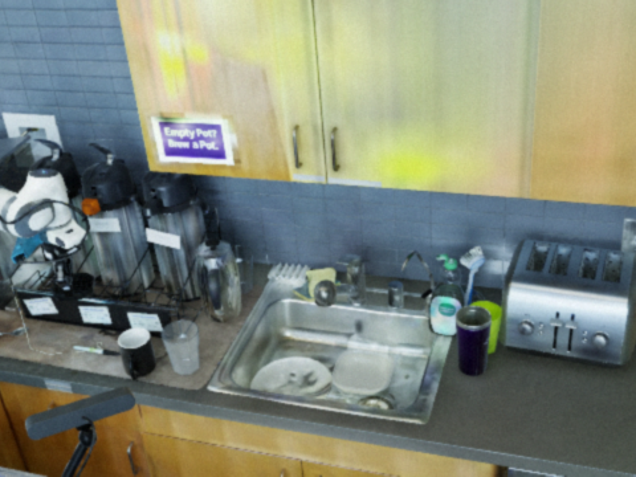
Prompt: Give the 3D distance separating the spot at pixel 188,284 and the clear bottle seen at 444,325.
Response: 0.71 m

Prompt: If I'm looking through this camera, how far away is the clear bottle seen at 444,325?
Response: 2.28 m

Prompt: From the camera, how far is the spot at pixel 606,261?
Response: 2.21 m

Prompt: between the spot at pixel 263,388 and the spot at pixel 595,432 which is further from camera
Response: the spot at pixel 263,388

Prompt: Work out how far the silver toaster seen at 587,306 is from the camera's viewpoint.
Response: 2.09 m

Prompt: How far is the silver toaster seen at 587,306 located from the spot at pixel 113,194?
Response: 1.23 m

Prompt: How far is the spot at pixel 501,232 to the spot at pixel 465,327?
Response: 0.39 m

